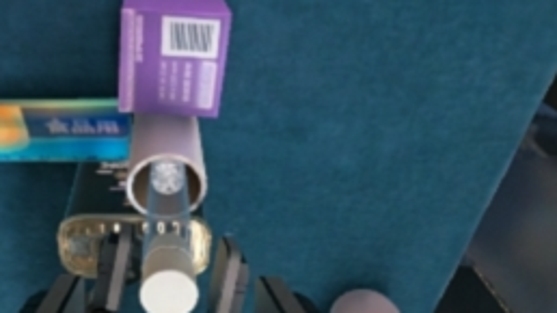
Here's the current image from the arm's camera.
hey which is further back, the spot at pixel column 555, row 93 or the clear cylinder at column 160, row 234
the spot at pixel column 555, row 93
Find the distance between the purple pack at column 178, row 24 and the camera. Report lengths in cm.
26.5 cm
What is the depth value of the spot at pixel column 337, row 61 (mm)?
355 mm
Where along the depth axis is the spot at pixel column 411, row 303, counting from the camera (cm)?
53.1 cm
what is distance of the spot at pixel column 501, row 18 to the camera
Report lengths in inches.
14.4 in
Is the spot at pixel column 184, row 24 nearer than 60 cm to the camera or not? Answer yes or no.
yes
